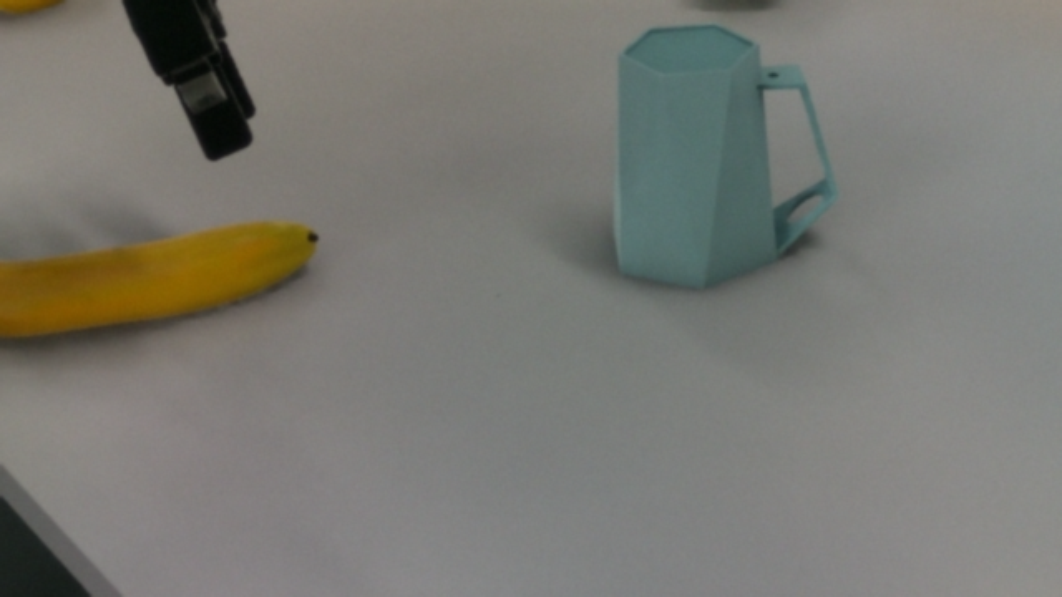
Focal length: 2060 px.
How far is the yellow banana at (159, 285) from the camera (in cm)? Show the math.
True size: about 3.5 cm
Endpoints: (152, 242), (164, 316)
Size in the image = sqrt((164 - 152)^2 + (316 - 242)^2) = 75 px
Depth = focal length * true size / size in the image = 2060 * 3.5 / 75 = 96.1 cm
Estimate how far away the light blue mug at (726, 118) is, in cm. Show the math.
True size: about 11.9 cm
Endpoints: (726, 28), (726, 280)
Size in the image = 280 - 28 = 252 px
Depth = focal length * true size / size in the image = 2060 * 11.9 / 252 = 97.3 cm
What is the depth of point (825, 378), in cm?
89.9
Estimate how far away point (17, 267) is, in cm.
96.1
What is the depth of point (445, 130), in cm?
114.4
